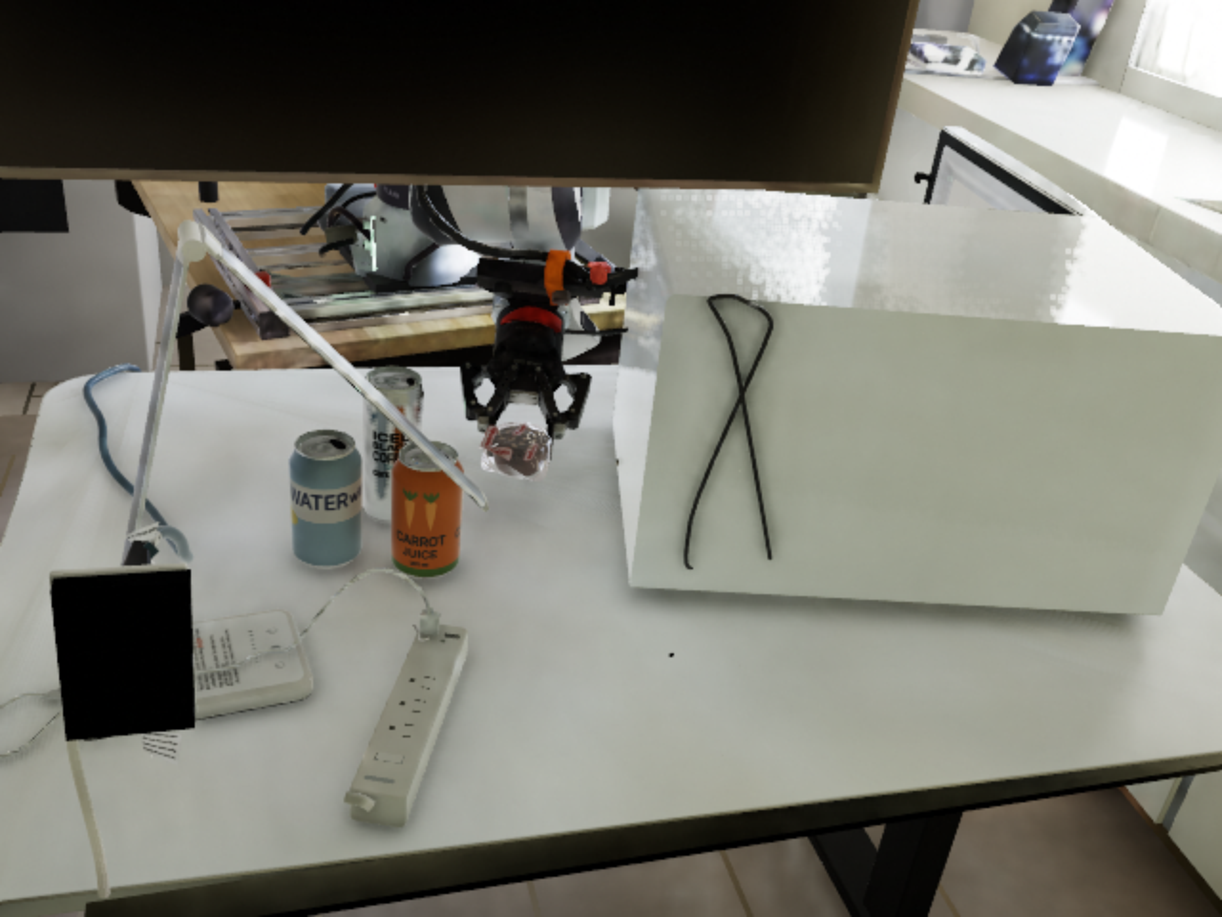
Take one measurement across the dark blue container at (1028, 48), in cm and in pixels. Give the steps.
True size ≈ 13.9 cm
Endpoints: (1010, 33), (1065, 60)
Size in pixels = √((1065 - 1010)² + (60 - 33)²) = 61 px
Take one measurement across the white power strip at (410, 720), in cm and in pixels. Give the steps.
True size ≈ 4.7 cm
Endpoints: (384, 710), (439, 732)
Size in pixels = √((439 - 384)² + (732 - 710)²) = 59 px
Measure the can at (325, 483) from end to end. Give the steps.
True size ≈ 13.0 cm
Endpoints: (325, 430), (325, 568)
Size in pixels = 568 - 430 = 138 px
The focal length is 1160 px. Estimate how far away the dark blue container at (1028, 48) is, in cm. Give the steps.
Distance = focal length · true size / size in pixels = 1160 · 13.9 / 61 = 264.3 cm
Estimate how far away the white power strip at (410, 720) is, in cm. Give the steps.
Distance = focal length · true size / size in pixels = 1160 · 4.7 / 59 = 92.4 cm
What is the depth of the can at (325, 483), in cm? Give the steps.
Distance = focal length · true size / size in pixels = 1160 · 13.0 / 138 = 109.3 cm
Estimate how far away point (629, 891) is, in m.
1.733
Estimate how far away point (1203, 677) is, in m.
1.086
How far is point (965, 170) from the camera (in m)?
1.589
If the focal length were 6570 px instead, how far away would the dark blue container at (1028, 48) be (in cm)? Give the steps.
Distance = focal length · true size / size in pixels = 6570 · 13.9 / 61 = 1497.1 cm
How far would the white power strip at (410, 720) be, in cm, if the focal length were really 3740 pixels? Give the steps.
Distance = focal length · true size / size in pixels = 3740 · 4.7 / 59 = 297.9 cm
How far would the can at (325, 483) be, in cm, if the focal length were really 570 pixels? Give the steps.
Distance = focal length · true size / size in pixels = 570 · 13.0 / 138 = 53.7 cm
